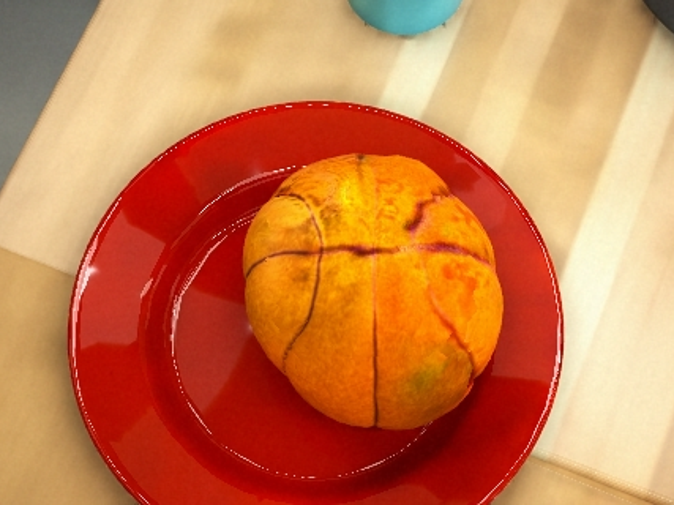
From where the picture was taken, the orange pumpkin at (x=409, y=327) is about 0.728 m away.
From the spot at pixel (x=499, y=213) to the orange pumpkin at (x=409, y=327) it is 0.132 m.
Depth comparison of the spot at pixel (x=351, y=411) and the spot at pixel (x=469, y=145): the farther is the spot at pixel (x=469, y=145).
The spot at pixel (x=499, y=213) is at a depth of 0.835 m.
Ranking the spot at pixel (x=283, y=30) and the spot at pixel (x=270, y=248) by depth, the farther comes out as the spot at pixel (x=283, y=30).
The distance between the lens and the spot at pixel (x=428, y=16) is 0.887 m.
The 3D distance between the spot at pixel (x=270, y=248) and the spot at pixel (x=469, y=145) comes to 0.179 m.
